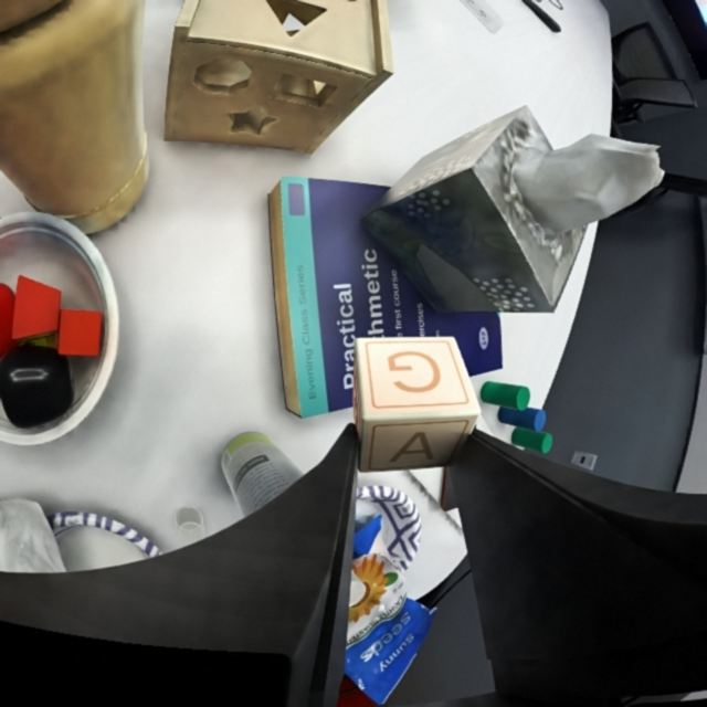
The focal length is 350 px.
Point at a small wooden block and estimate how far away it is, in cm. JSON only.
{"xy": [417, 424], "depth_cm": 8.1}
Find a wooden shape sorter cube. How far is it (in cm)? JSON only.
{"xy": [224, 93], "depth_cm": 18.6}
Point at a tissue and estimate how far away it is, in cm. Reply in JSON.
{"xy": [571, 189], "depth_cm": 16.0}
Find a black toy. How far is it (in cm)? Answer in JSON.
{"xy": [43, 384], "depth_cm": 15.0}
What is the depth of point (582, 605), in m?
0.034
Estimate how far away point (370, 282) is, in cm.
28.9
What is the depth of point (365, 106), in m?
0.322
